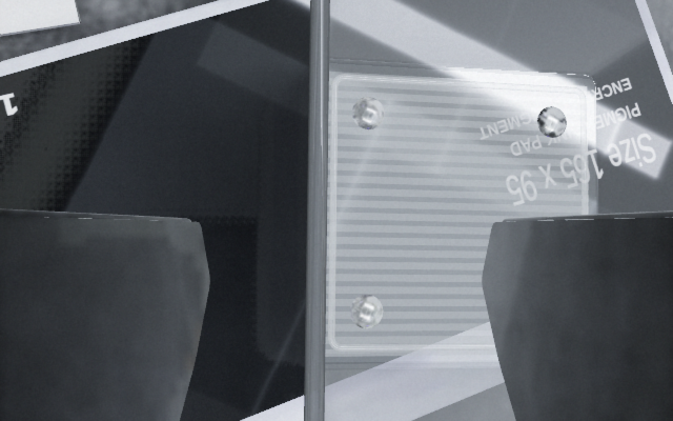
- the surface at (x=236, y=339) lateral side vs the fingertips: left
- sideways move to the surface at (x=281, y=43) (centimetres; count right as positive): -1.6
- the surface at (x=255, y=411) left/right from fingers (centimetres; positive means right): -2.2
- the surface at (x=255, y=411) forward offset from the gripper tips along the approach axis (centimetres): 3.0
